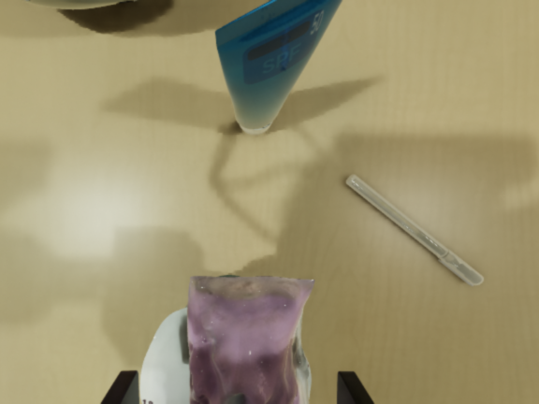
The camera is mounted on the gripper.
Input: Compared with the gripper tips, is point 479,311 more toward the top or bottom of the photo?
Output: top
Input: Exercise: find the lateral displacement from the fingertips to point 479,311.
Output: right by 213 mm
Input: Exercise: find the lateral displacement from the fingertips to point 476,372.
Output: right by 212 mm
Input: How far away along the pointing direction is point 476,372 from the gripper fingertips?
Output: 106 mm
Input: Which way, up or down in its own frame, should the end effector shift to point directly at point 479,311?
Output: down
